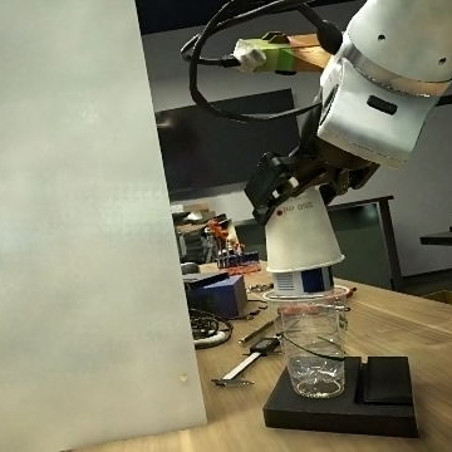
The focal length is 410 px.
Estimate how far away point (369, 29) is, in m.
0.293
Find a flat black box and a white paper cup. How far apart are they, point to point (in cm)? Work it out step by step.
Flat black box: pixel (382, 384), depth ≈ 45.9 cm
White paper cup: pixel (296, 245), depth ≈ 44.2 cm
Gap in the image plane ≈ 18.5 cm
Depth gap = 45.9 − 44.2 = 1.7 cm
Distance = √(gap in the image plane² + depth gap²) = √(18.5² + 1.7²) = 18.6 cm
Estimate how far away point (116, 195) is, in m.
0.489
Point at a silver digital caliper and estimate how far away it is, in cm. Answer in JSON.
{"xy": [264, 350], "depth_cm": 68.9}
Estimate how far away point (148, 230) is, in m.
0.488
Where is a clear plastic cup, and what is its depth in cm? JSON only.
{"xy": [322, 322], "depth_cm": 43.5}
